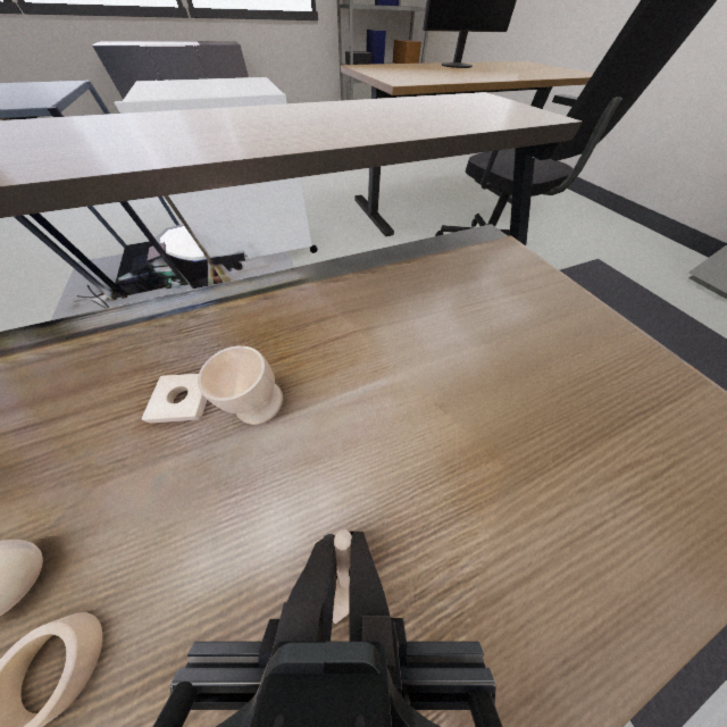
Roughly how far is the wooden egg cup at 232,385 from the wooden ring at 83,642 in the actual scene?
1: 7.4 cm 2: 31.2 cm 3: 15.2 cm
3
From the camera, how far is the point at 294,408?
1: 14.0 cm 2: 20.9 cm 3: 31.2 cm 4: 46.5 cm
2
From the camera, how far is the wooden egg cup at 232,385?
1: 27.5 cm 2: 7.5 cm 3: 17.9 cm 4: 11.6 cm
3
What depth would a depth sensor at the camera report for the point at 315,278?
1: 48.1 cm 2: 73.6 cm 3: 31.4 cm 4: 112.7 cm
3
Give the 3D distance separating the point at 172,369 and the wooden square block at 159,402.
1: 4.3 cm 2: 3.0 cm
1
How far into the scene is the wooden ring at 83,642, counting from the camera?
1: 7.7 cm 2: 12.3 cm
2
